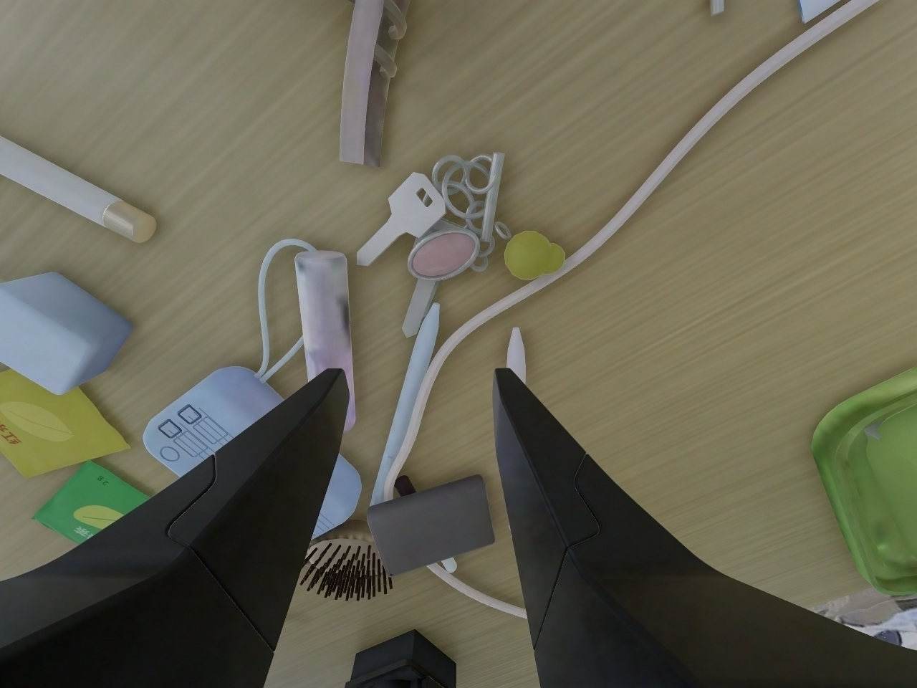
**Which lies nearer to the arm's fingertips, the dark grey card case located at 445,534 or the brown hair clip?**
brown hair clip

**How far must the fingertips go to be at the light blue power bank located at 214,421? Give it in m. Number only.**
0.141

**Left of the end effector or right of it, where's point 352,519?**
left

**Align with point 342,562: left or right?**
left

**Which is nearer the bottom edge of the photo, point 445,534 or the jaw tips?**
point 445,534

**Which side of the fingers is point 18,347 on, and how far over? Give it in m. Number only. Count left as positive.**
+0.190

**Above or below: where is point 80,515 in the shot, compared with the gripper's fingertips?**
below

